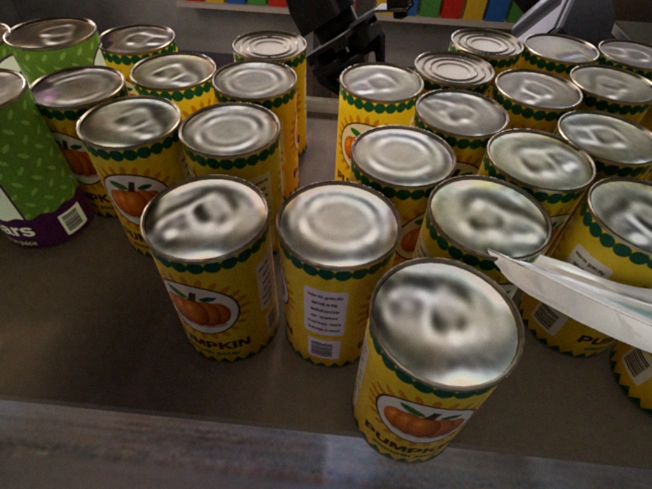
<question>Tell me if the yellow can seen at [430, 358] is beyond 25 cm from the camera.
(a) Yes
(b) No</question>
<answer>(b) No</answer>
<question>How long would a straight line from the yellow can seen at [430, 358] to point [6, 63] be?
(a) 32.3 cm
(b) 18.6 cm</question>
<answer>(a) 32.3 cm</answer>
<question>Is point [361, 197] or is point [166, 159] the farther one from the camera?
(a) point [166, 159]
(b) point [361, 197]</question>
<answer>(a) point [166, 159]</answer>
